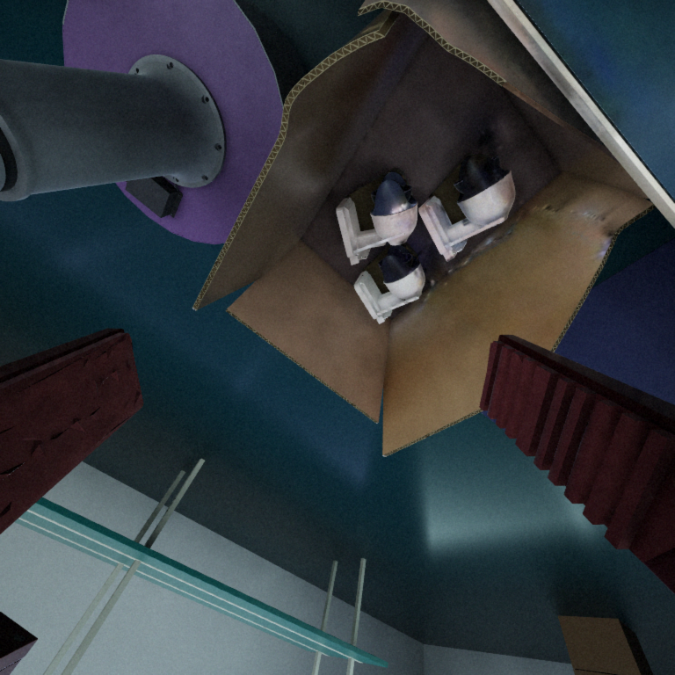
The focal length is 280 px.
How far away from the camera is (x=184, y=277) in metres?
1.346

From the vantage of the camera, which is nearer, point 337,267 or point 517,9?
point 517,9

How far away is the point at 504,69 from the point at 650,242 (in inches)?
39.78

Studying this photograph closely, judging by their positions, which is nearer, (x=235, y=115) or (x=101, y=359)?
(x=101, y=359)

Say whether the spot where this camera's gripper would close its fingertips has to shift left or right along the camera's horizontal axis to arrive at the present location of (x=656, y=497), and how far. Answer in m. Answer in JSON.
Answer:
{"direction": "right", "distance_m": 0.050}

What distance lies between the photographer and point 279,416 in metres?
1.854

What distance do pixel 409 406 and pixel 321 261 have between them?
56.6cm

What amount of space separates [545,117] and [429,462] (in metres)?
1.752

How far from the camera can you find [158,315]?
5.044 ft

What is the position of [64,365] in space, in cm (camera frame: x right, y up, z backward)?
(-5.1, -0.5, -5.3)

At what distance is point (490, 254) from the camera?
752mm

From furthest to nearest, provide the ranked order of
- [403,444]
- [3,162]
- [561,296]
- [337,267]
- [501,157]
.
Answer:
[337,267], [501,157], [403,444], [561,296], [3,162]

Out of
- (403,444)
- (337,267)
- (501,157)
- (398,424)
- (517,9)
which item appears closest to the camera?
(517,9)

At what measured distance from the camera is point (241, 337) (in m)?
1.503

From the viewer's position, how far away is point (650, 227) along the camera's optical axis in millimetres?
848

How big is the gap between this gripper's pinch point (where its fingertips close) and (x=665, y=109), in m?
0.335

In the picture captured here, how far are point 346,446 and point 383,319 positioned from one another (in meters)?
1.242

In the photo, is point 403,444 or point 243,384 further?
point 243,384

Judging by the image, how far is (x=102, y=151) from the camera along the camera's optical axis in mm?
455

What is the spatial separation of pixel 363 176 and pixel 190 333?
49.23 inches

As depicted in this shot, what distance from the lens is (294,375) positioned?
1587 mm

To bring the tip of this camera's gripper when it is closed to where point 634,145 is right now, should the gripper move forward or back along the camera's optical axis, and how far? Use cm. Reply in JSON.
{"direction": "forward", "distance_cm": 14.9}

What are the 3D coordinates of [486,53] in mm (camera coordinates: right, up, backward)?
(136, 260, -259)

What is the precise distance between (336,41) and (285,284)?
0.664 m

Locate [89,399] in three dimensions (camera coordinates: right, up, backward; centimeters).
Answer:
(-5.1, -1.3, -5.9)

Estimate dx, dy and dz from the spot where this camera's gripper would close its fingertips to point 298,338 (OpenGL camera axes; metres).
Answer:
(-0.089, 0.006, -0.608)

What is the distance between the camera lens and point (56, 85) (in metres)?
0.400
